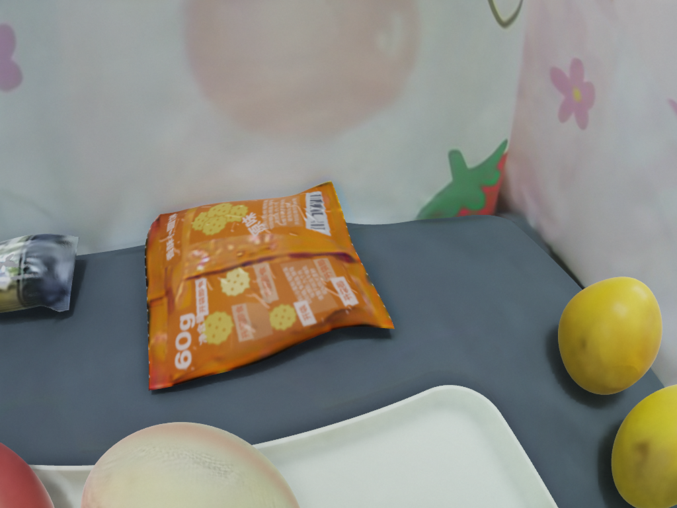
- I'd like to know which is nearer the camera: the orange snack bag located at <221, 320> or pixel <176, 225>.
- the orange snack bag located at <221, 320>
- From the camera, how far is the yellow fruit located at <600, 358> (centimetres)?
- 14.6 centimeters
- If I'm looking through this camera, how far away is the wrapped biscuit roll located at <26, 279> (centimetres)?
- 14.1 centimeters
